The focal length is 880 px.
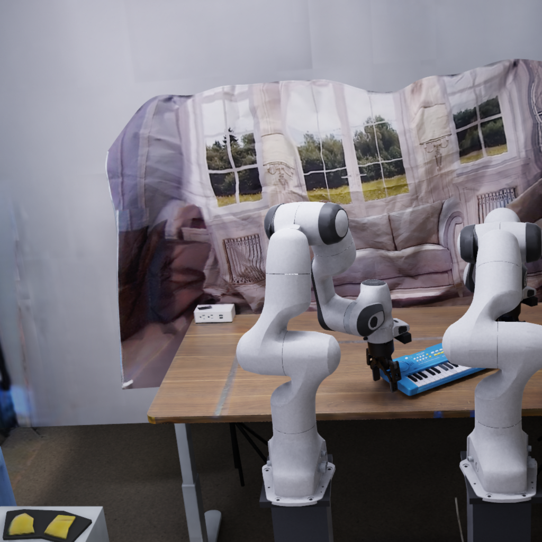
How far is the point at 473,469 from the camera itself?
2159mm

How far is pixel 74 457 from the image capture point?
406.6cm

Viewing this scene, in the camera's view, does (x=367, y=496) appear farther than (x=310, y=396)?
Yes

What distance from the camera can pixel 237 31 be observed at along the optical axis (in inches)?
144.24

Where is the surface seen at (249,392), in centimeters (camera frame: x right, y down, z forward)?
(-6.6, 37.1, 268.1)

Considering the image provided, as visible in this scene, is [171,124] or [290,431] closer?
[290,431]

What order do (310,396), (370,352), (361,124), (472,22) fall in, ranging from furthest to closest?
(472,22)
(361,124)
(370,352)
(310,396)

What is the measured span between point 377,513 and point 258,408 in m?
1.140

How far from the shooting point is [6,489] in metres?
3.348

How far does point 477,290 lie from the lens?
83.26 inches

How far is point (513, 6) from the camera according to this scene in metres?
3.537

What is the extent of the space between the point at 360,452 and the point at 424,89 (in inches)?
68.20

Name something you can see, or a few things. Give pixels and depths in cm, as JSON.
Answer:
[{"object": "white box", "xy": [224, 312], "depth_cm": 317.6}]

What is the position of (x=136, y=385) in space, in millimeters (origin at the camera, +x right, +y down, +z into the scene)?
(-513, 436, 3351)

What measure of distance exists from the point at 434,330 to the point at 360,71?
126.1 centimetres

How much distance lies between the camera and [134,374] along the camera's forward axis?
3335 mm

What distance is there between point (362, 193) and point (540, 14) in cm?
121.9

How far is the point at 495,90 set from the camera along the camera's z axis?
2897 millimetres
